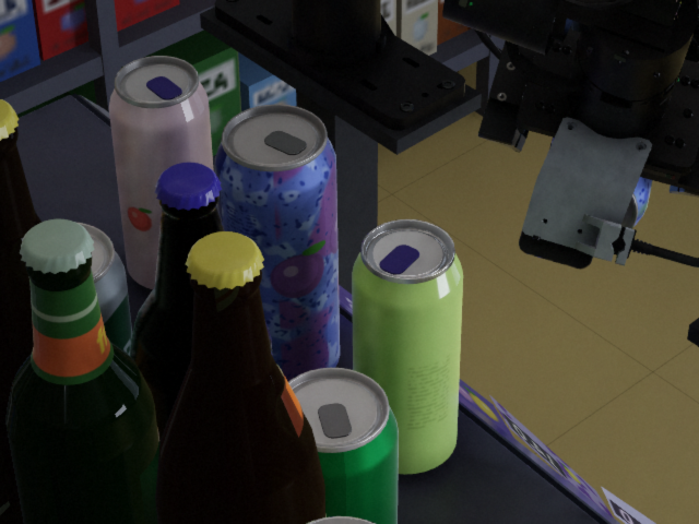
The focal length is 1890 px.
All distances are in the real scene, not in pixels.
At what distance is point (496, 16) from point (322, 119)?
387 mm

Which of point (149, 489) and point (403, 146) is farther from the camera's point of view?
point (403, 146)

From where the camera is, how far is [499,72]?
43.09 inches

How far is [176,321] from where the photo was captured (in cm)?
92.0

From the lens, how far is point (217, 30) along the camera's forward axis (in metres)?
1.37

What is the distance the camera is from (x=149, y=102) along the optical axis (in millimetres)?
1078

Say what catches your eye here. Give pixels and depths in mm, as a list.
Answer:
- tall light green can (417,362): 986 mm
- tall brown bottle (229,381): 778 mm

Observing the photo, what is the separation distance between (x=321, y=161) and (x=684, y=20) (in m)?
0.20

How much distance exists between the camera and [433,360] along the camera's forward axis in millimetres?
988

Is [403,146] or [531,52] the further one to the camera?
[403,146]

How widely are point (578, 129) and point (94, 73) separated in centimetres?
182.1

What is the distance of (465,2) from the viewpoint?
982mm

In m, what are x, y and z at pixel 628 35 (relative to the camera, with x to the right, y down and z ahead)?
(0.142, -0.115, 0.960)

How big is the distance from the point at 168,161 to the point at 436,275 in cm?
21.1

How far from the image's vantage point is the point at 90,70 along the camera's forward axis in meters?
2.78

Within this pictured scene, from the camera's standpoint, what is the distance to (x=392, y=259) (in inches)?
38.13

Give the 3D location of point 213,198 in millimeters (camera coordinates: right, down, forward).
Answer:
(-64, -30, 885)

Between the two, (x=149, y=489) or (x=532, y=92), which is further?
(x=532, y=92)
